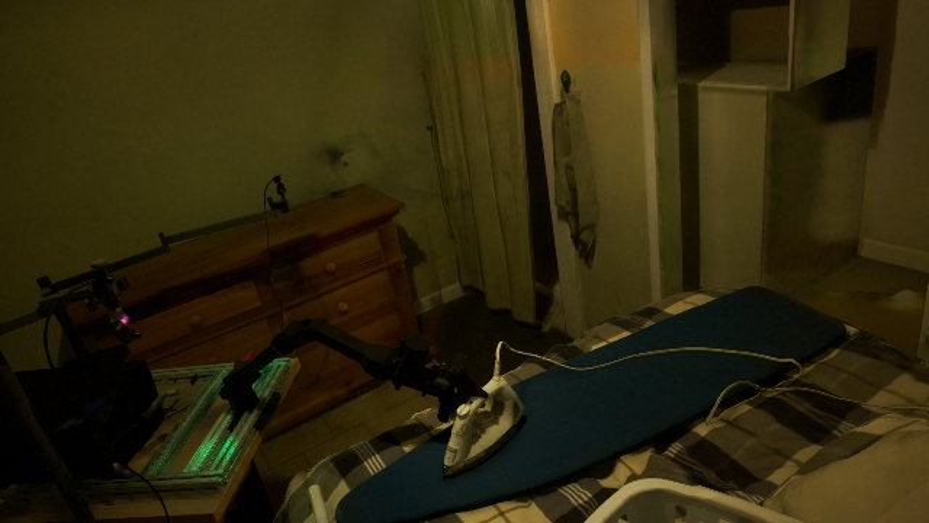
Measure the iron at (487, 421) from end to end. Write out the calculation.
True size: about 22.7 cm
Opposite edges: (444, 459), (517, 396)
Size in the image = sqrt((517 - 444)^2 + (459 - 396)^2) = 96 px
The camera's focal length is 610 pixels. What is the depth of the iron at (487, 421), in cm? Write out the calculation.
Distance from the camera = focal length * true size / size in the image = 610 * 22.7 / 96 = 144.2 cm
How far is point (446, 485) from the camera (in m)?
1.337
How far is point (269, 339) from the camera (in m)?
2.621
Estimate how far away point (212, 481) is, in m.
1.423
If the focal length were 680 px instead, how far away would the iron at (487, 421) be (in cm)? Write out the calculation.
Distance from the camera = focal length * true size / size in the image = 680 * 22.7 / 96 = 160.8 cm
